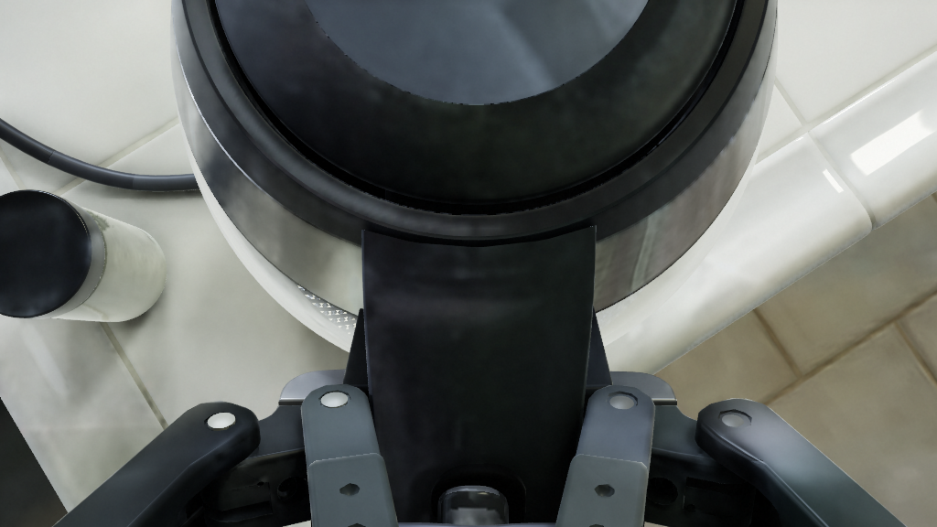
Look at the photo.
Forward distance along the tool axis, fingertips to the black power cord?
A. 34.8cm B. 20.7cm
Answer: B
Is the target, the black power cord, left or right of where the fingers are?
A. right B. left
Answer: B
